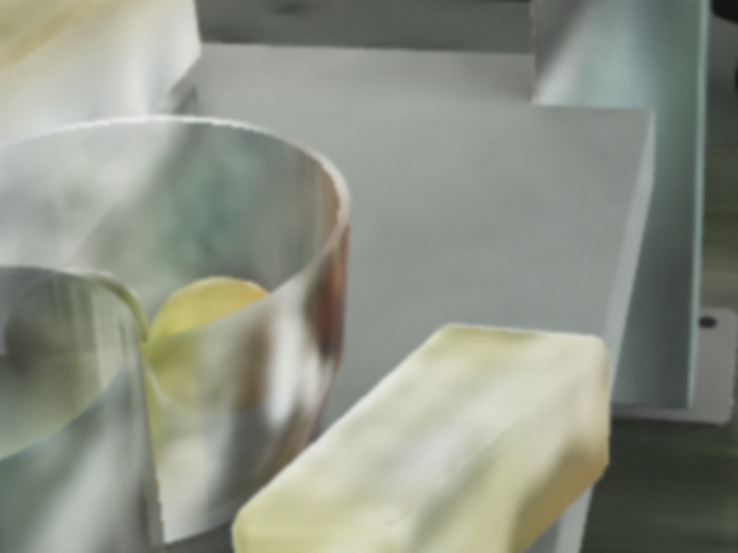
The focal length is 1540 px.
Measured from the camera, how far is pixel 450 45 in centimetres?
108.1

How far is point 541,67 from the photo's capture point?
617 millimetres

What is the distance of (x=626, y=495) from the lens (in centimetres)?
64.4

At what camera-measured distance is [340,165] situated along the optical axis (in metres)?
0.590

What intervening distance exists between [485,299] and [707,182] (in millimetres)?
415

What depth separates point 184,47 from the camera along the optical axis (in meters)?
0.652

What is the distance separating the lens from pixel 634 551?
61.4 centimetres

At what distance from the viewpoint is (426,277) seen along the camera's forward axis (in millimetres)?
513

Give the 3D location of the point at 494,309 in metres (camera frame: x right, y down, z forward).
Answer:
(0.041, 0.011, 0.493)

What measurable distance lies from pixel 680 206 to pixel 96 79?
24.1 centimetres

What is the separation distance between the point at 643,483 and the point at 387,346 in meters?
0.214

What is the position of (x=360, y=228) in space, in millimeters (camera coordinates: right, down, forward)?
(-3, -17, 546)

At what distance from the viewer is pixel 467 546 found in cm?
36.3
